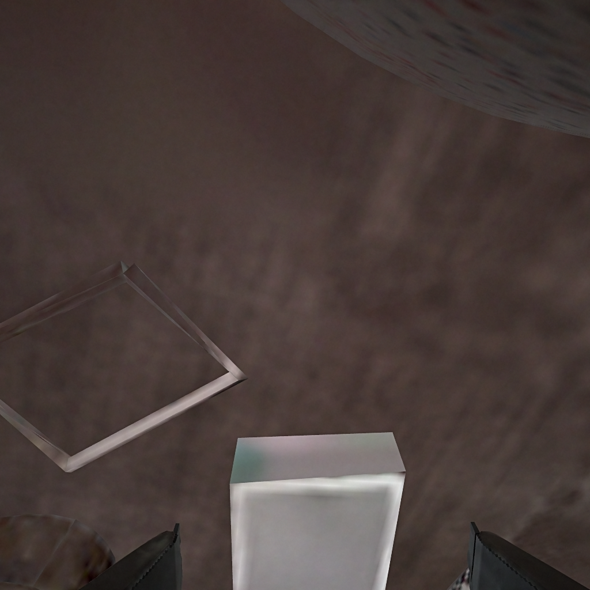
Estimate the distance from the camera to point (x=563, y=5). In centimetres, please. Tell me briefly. Depth: 1.7 centimeters.
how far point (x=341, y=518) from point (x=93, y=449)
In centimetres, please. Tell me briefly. Straight line: 5.5 centimeters.
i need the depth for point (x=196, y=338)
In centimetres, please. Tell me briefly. Roughly 8.1 centimeters from the viewpoint.
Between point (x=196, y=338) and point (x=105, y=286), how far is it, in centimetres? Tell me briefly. Approximately 1.9 centimeters.
